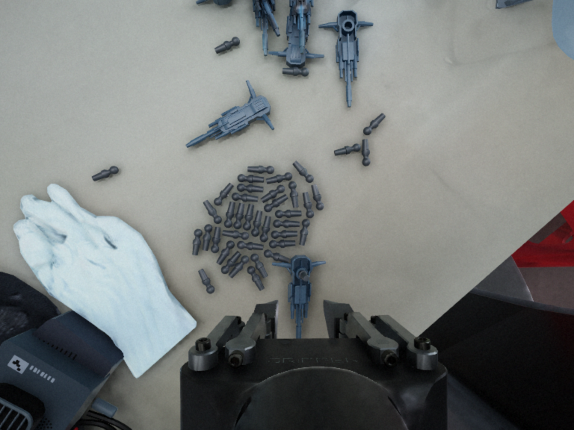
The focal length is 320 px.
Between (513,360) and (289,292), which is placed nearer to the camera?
(289,292)

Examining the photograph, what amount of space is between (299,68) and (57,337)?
29.9 centimetres

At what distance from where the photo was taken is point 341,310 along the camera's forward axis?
0.585 feet

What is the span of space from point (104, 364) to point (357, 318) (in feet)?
0.728

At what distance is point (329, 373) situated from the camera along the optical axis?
0.268 ft

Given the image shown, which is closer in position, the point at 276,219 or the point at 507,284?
the point at 276,219

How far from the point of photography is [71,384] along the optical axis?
236 millimetres

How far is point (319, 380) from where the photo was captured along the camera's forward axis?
0.078 meters

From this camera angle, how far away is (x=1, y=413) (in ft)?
0.722

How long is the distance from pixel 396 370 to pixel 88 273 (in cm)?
26.3

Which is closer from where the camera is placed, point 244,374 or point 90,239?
point 244,374

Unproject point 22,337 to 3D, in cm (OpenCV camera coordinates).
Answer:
(-20.5, 9.5, 24.5)

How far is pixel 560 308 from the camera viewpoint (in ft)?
1.320

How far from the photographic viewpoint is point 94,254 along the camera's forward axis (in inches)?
10.65

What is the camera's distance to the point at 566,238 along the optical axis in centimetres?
86.4

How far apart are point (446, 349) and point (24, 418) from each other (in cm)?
45.1

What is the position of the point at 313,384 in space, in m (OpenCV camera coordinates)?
(0.006, 0.041, 0.077)
